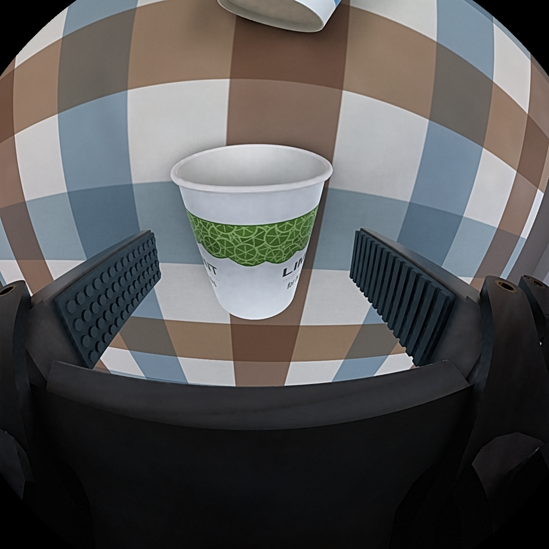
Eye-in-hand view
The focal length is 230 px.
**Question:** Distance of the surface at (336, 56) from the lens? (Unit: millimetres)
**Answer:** 88 mm.

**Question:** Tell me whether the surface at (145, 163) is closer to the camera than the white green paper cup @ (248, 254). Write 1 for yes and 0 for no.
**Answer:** 0

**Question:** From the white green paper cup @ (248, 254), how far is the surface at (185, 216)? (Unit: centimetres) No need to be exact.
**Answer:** 8 cm.

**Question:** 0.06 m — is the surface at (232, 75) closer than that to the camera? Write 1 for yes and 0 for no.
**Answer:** 0

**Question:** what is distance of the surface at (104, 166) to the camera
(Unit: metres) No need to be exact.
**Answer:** 0.12 m.

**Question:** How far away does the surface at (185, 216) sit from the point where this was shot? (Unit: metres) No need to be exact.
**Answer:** 0.14 m.

